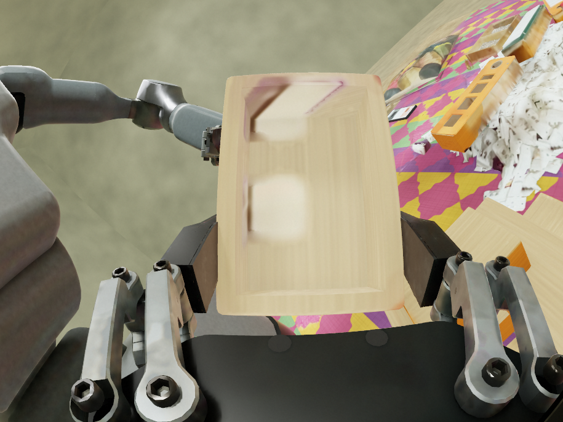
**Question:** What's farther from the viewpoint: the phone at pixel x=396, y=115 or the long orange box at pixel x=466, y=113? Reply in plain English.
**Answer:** Comparing how far the phone at pixel x=396, y=115 and the long orange box at pixel x=466, y=113 are from the camera, the farther is the phone.

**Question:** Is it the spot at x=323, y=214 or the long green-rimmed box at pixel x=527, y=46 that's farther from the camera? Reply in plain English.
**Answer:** Checking the spot at x=323, y=214 against the long green-rimmed box at pixel x=527, y=46, the farther from the camera turns out to be the long green-rimmed box at pixel x=527, y=46.

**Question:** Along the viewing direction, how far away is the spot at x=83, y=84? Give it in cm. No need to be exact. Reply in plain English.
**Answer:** In this image, the depth of the spot at x=83, y=84 is roughly 40 centimeters.

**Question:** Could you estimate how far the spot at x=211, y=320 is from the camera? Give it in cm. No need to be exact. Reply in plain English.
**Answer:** Looking through the camera, the spot at x=211, y=320 is about 31 centimeters away.

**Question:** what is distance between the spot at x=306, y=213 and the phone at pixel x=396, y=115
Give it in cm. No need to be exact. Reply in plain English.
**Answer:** The segment joining the spot at x=306, y=213 and the phone at pixel x=396, y=115 has a length of 91 centimeters.

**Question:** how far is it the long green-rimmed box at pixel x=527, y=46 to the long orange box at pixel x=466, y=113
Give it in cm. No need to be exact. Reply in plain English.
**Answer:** Measured in 3D, the distance from the long green-rimmed box at pixel x=527, y=46 to the long orange box at pixel x=466, y=113 is 24 centimeters.

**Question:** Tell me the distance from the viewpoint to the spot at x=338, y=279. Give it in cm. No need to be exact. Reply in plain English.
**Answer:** The camera is separated from the spot at x=338, y=279 by 13 centimeters.

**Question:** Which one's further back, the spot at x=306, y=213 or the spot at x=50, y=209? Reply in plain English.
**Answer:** Ranking the spot at x=306, y=213 and the spot at x=50, y=209 by depth, the farther comes out as the spot at x=50, y=209.

